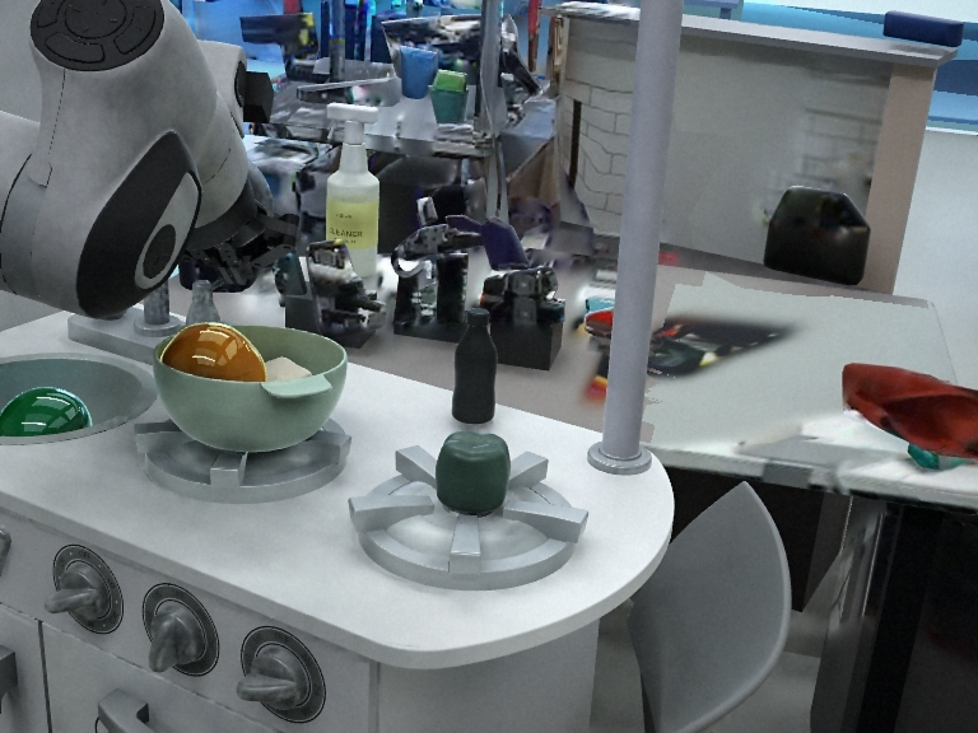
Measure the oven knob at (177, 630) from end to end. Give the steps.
Physical span: about 3.3 cm
Opposite edges: (174, 664), (180, 607)
Span in pixels = sqrt((180 - 174)^2 + (664 - 607)^2) = 57 px
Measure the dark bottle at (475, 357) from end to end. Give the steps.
Physical span: about 8.3 cm
Opposite edges: (472, 424), (478, 308)
Span in pixels = sqrt((478 - 472)^2 + (424 - 308)^2) = 116 px
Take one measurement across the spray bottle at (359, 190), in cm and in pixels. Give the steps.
Physical span: about 7.9 cm
Opposite edges: (327, 190), (379, 190)
Span in pixels = 379 - 327 = 52 px
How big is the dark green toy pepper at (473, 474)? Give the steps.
Physical span: about 4.9 cm
Opposite edges: (473, 431), (473, 512)
Span in pixels = 512 - 431 = 81 px
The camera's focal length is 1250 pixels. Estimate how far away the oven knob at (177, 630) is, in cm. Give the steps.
Distance = focal length * physical span / span in pixels = 1250 * 3.3 / 57 = 72.4 cm
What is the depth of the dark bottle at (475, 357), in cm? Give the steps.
Distance = focal length * physical span / span in pixels = 1250 * 8.3 / 116 = 89.4 cm
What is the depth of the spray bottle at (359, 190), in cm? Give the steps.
Distance = focal length * physical span / span in pixels = 1250 * 7.9 / 52 = 189.9 cm
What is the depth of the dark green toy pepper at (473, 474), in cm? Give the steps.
Distance = focal length * physical span / span in pixels = 1250 * 4.9 / 81 = 75.6 cm
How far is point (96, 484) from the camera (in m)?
0.779
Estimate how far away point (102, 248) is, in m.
0.659
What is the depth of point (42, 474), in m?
0.788
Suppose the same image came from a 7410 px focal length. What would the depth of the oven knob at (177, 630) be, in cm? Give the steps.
Distance = focal length * physical span / span in pixels = 7410 * 3.3 / 57 = 429.0 cm
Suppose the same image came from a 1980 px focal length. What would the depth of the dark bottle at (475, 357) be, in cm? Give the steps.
Distance = focal length * physical span / span in pixels = 1980 * 8.3 / 116 = 141.7 cm
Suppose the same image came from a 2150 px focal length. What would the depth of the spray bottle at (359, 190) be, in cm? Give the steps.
Distance = focal length * physical span / span in pixels = 2150 * 7.9 / 52 = 326.6 cm
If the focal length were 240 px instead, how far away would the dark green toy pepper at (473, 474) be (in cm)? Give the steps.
Distance = focal length * physical span / span in pixels = 240 * 4.9 / 81 = 14.5 cm
